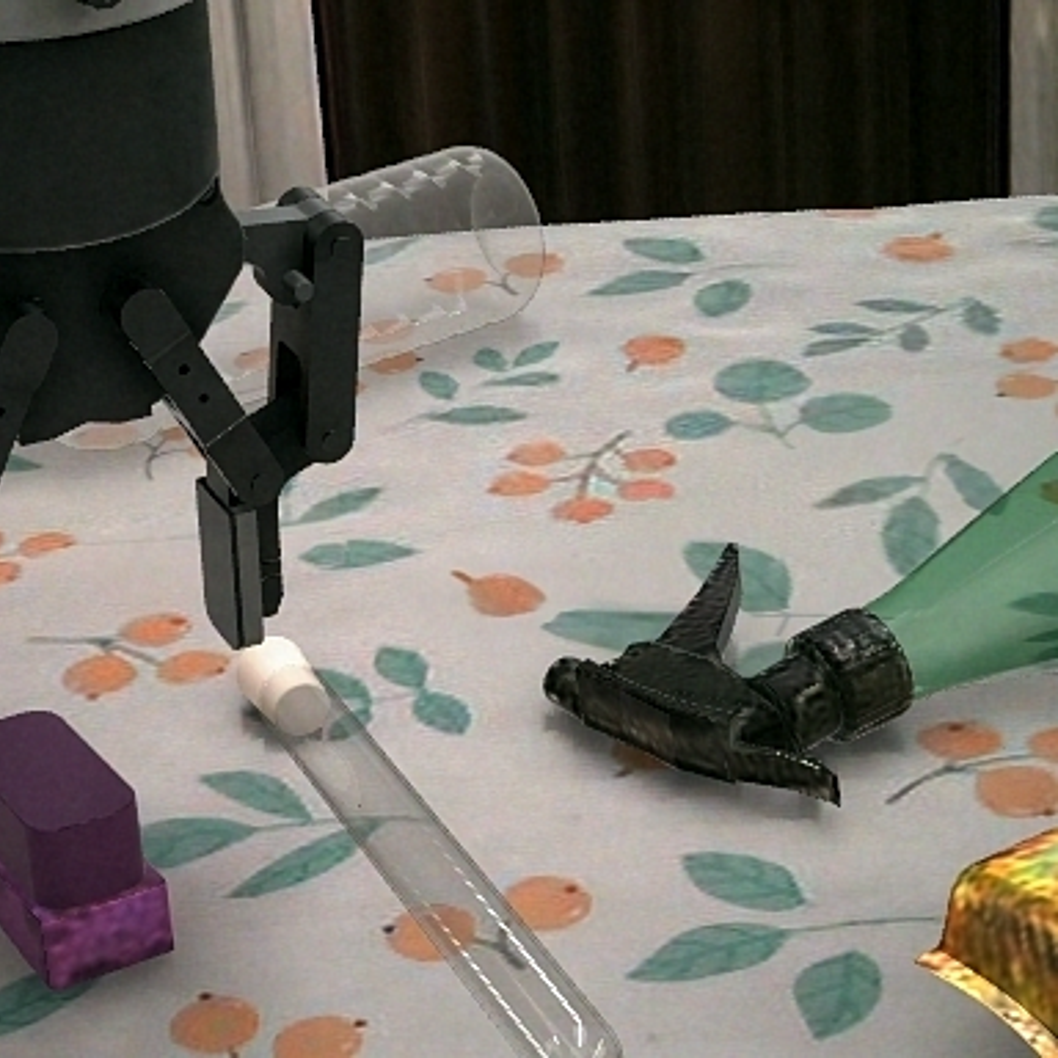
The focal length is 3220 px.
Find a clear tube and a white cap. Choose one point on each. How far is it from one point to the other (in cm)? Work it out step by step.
Clear tube: pixel (489, 938), depth ≈ 72.7 cm
White cap: pixel (260, 665), depth ≈ 86.3 cm
Gap in the image plane ≈ 7.9 cm
Depth gap = 86.3 - 72.7 = 13.6 cm
Total distance = √(gap in the image plane² + depth gap²) = √(7.9² + 13.6²) = 15.7 cm
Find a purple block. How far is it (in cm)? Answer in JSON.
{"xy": [75, 894], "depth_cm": 75.3}
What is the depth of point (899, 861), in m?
0.779
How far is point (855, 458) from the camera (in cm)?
99.4
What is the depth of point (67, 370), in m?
0.707
